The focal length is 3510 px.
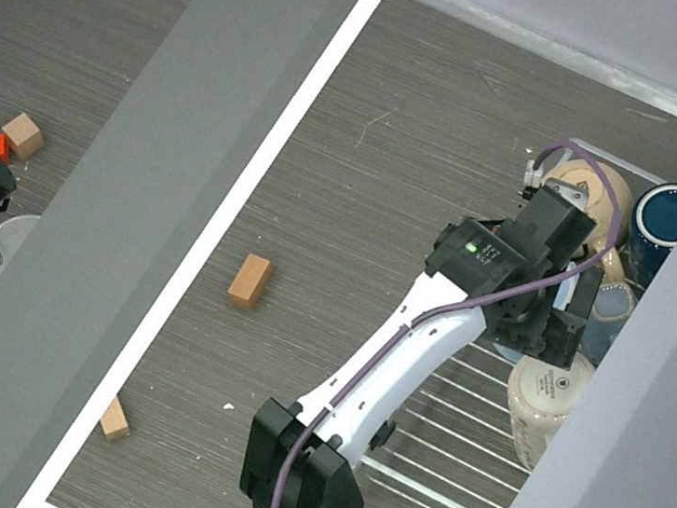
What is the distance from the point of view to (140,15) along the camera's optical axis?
3.784 m

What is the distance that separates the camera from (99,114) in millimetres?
3727

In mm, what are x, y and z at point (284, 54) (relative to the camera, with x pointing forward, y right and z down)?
(1504, -23, -85)

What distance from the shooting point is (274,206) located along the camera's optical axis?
11.964 ft

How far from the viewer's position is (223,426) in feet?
11.564

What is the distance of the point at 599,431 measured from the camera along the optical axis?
2537 mm

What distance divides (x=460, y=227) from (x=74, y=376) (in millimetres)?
1608

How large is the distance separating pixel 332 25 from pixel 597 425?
40.83 inches

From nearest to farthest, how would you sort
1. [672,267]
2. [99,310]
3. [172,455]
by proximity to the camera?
[99,310], [672,267], [172,455]

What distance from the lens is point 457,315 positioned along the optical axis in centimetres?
299.2

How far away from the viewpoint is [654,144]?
3.635 m

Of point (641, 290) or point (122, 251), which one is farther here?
point (641, 290)

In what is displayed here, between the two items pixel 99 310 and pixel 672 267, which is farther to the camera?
pixel 672 267

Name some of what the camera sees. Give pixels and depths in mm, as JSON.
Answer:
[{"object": "tan wooden block", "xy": [21, 137], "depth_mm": 3687}, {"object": "metal dish rack", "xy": [385, 432], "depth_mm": 3408}, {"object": "brown wooden block", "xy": [244, 290], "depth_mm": 3572}]

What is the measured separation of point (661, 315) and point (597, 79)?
1182 mm

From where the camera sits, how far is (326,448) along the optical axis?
2.950 meters

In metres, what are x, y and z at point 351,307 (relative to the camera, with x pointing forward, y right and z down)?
(3.577, 0.013, 0.054)

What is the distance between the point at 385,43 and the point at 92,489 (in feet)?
1.943
